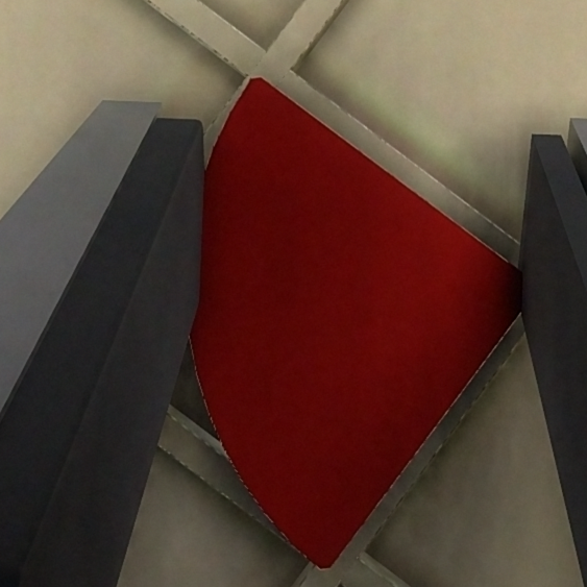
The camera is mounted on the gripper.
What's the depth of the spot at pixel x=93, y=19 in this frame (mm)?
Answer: 100 mm
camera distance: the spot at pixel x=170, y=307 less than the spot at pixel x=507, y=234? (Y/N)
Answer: Y
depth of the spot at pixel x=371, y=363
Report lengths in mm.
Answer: 79 mm
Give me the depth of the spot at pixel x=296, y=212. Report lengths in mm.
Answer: 79 mm
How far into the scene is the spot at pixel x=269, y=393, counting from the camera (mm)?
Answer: 80 mm
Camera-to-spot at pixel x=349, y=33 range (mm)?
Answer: 99 mm
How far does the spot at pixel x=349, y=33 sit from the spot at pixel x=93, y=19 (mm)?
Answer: 22 mm
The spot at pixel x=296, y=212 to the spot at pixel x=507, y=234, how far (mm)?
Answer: 24 mm
